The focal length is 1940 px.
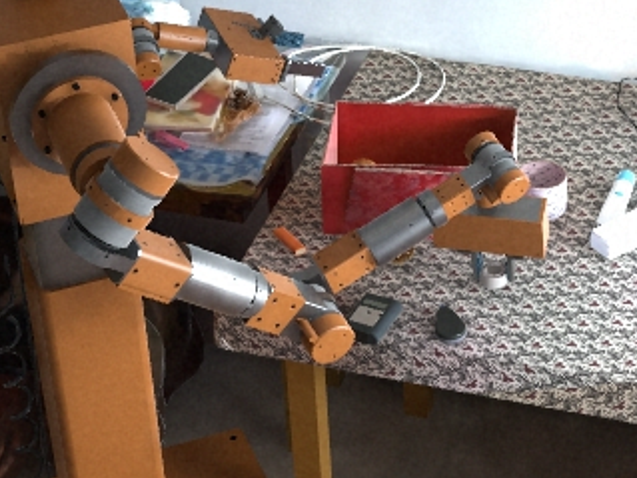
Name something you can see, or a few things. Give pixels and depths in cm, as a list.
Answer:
- white rectangular case (606, 239): 284.1 cm
- blue patterned cloth (220, 169): 311.2 cm
- black rectangular slab (190, 73): 326.8 cm

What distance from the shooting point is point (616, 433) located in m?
3.64

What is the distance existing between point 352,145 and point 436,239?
0.38m

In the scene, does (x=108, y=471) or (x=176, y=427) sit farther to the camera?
(x=176, y=427)

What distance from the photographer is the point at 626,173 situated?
117.01 inches

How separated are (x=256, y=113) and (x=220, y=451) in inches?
22.54

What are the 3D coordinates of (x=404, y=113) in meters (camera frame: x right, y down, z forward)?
(0.133, -0.195, 3.003)

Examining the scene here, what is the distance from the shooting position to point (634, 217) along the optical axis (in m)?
2.88

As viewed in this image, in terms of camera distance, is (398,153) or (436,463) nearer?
(398,153)

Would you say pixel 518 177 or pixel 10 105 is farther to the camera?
pixel 518 177

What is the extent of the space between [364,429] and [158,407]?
1.305 ft

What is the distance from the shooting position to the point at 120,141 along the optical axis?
7.345 ft

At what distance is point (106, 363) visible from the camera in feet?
8.85

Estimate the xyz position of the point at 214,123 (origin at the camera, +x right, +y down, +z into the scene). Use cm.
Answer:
(-17.0, -18.9, 317.6)

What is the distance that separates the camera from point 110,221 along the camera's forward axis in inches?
85.34

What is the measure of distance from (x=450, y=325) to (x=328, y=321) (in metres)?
0.33

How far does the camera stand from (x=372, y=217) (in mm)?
2899

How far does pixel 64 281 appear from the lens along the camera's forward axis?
2608mm
